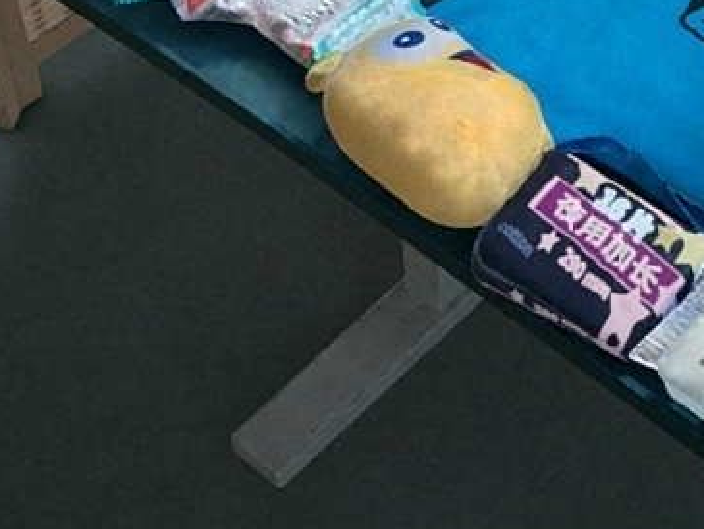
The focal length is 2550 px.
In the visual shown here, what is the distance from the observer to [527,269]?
167.0cm

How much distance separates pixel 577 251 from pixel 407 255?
0.935 m

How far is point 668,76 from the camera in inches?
71.37

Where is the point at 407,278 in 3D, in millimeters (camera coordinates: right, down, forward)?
(58, 15, 2641)

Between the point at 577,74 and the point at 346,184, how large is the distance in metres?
0.185

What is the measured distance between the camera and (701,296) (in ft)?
5.433

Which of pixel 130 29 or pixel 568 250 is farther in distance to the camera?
pixel 130 29

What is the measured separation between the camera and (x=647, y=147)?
1775 millimetres

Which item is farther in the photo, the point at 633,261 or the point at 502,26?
the point at 502,26

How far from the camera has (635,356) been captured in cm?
163.3

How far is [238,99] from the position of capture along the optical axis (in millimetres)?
1831

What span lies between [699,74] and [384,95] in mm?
252

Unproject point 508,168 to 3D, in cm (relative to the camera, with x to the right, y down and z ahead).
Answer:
(10.3, -6.3, 168.4)

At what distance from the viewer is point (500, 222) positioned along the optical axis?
5.513ft

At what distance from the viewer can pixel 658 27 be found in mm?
1840

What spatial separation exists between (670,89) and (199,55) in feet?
1.120

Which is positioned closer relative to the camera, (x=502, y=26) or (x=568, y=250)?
(x=568, y=250)
